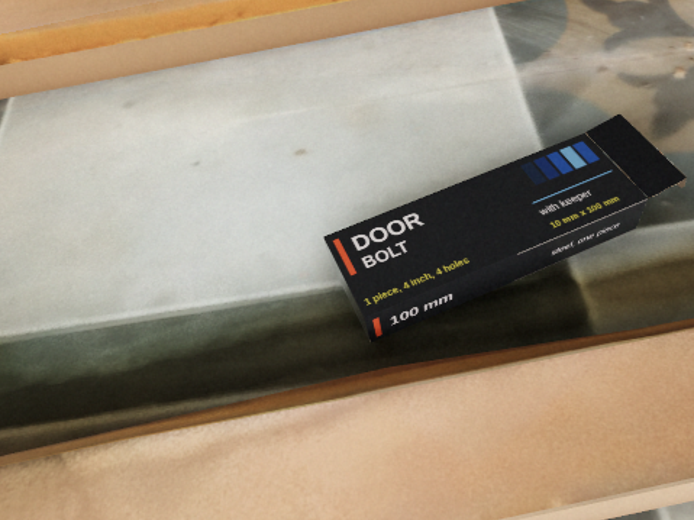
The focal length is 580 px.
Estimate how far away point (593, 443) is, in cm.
18.5
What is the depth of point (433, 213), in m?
0.26
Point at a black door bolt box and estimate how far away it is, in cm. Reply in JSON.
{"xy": [578, 177], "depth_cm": 25.8}
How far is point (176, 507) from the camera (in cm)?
18.6
